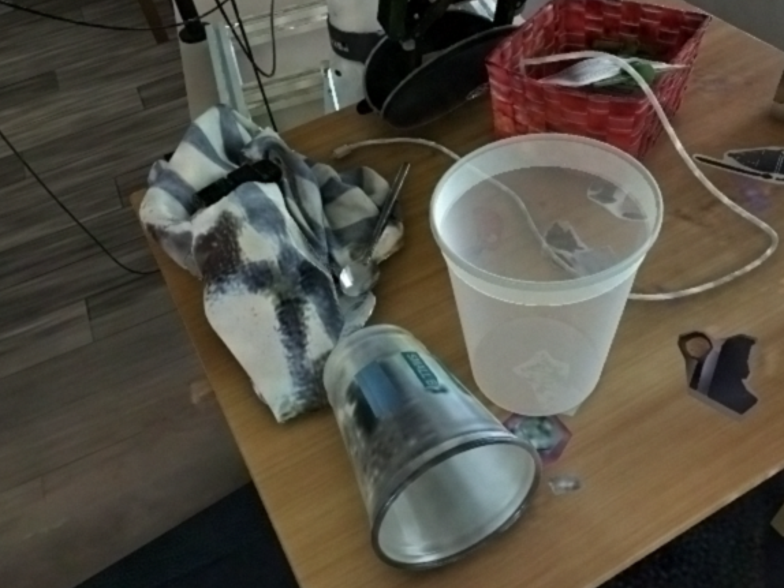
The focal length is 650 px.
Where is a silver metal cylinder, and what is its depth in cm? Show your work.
Position in the image: (383, 396)
Edge pixels: (404, 329), (471, 553)
Size in the image = √((471 − 404)² + (553 − 329)²) = 234 px
Physical size ≈ 13.5 cm
Depth = focal length × physical size / size in the image = 650 × 13.5 / 234 = 37.5 cm
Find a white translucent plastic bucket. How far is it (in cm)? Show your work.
Position in the image: (537, 210)
Edge pixels: (476, 381), (577, 135)
Size in the image = √((577 − 476)² + (381 − 135)²) = 266 px
Physical size ≈ 15.4 cm
Depth = focal length × physical size / size in the image = 650 × 15.4 / 266 = 37.6 cm
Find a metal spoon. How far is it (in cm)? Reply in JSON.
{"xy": [359, 274], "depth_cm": 49.1}
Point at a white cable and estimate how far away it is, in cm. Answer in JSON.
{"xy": [671, 295], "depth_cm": 44.1}
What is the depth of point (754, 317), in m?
0.44
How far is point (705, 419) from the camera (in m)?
0.40
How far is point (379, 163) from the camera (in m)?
0.59
